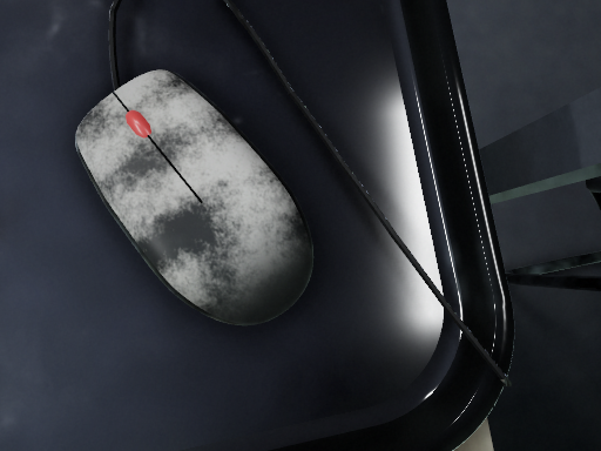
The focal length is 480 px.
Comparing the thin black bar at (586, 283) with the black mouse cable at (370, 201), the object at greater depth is the thin black bar.
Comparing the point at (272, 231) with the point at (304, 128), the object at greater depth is the point at (304, 128).
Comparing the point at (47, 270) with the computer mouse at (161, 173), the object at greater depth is the point at (47, 270).
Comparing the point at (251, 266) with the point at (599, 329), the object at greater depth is the point at (599, 329).
